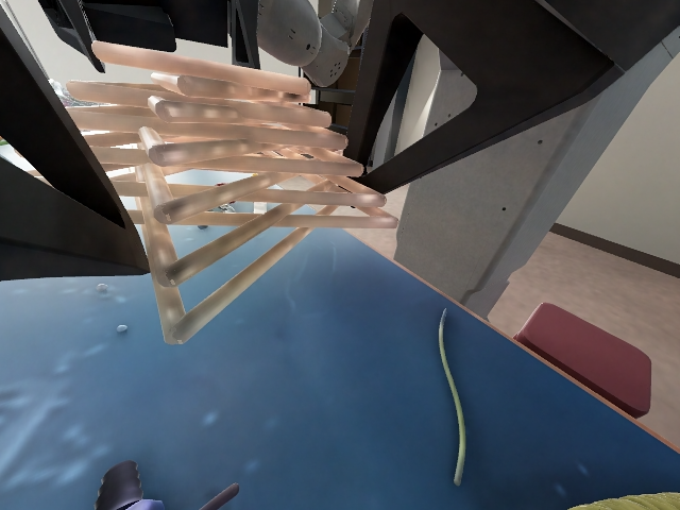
Q1. How far is the spot at (271, 458) from me, looking through this camera? Use cm.
A1. 12.0

Q2. Camera distance of the spot at (352, 220)? Use cm.
A2. 8.0

Q3. what is distance of the spot at (135, 186) to the camera
Use cm.
A3. 6.7

Q4. how much deeper in the frame is the spot at (440, 80) than the spot at (351, 165)
Use cm.
A4. 23.8

